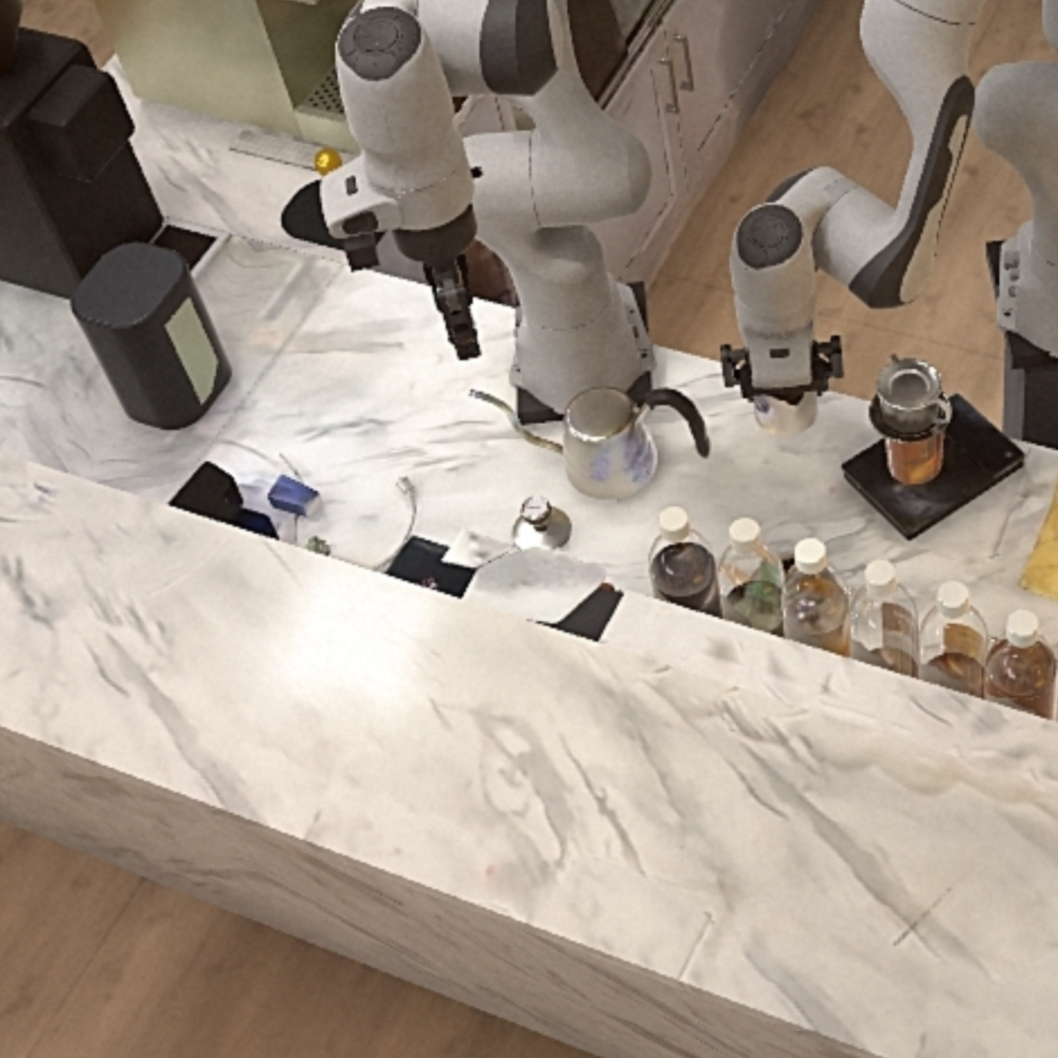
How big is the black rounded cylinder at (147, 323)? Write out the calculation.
Physical size: about 23.9 cm
Opposite edges: (110, 251), (198, 420)
Size in the image = sqrt((198 - 110)^2 + (420 - 251)^2) = 191 px
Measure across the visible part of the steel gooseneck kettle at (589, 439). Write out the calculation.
Physical size: about 13.0 cm
Opposite edges: (589, 389), (591, 496)
Size in the image = sqrt((591 - 589)^2 + (496 - 389)^2) = 107 px
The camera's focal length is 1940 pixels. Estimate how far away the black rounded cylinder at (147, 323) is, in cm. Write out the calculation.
Depth = focal length * physical size / size in the image = 1940 * 23.9 / 191 = 242.8 cm
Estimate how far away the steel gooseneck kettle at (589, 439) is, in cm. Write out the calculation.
Depth = focal length * physical size / size in the image = 1940 * 13.0 / 107 = 235.7 cm
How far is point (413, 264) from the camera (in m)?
2.828
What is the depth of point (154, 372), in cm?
239.9
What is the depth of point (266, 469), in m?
2.434
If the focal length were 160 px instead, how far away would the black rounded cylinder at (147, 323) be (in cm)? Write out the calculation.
Depth = focal length * physical size / size in the image = 160 * 23.9 / 191 = 20.0 cm
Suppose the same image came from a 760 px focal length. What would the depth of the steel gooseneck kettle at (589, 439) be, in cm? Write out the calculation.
Depth = focal length * physical size / size in the image = 760 * 13.0 / 107 = 92.3 cm
